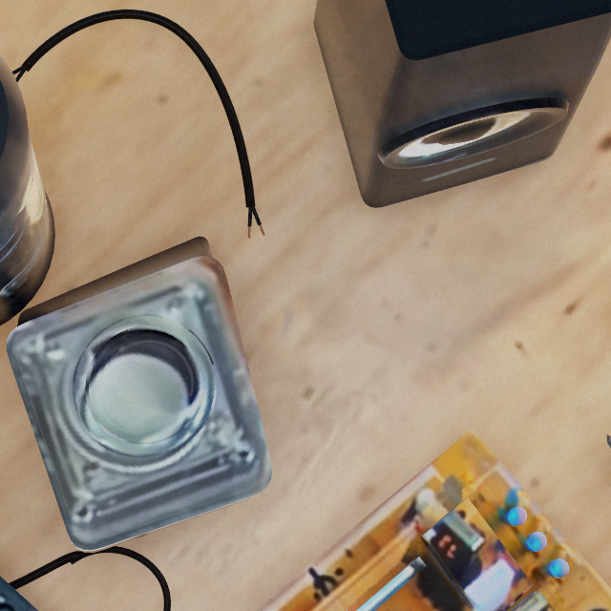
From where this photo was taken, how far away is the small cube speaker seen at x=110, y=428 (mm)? 1010
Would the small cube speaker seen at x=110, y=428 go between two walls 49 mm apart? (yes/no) No.
